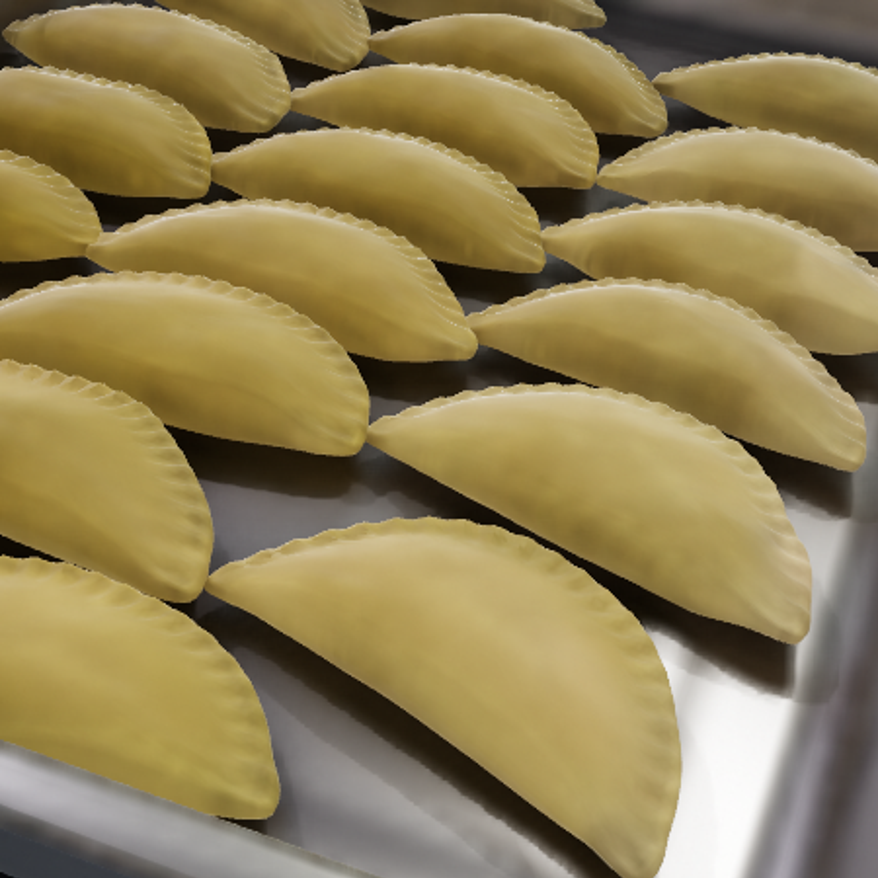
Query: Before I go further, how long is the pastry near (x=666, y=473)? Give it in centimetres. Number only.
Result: 7.2
